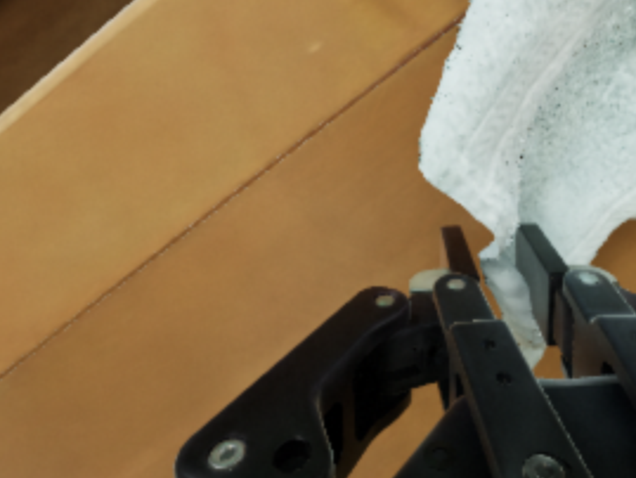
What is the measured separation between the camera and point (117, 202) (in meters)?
0.227

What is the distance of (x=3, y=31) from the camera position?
44.3cm

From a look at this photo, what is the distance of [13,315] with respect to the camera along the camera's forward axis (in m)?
0.260

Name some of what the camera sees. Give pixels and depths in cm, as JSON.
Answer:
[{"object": "white towel", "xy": [599, 95], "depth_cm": 16.2}]

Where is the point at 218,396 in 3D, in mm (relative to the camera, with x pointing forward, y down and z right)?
(270, 67, -42)

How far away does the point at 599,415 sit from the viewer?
0.277 feet

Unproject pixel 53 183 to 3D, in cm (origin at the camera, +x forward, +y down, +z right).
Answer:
(22.6, -3.0, -10.9)

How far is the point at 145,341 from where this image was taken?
25.9 centimetres

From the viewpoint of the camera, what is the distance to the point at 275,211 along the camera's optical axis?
22.1 centimetres

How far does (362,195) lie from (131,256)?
0.349ft

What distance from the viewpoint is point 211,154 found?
212 millimetres

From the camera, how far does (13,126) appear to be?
216 mm
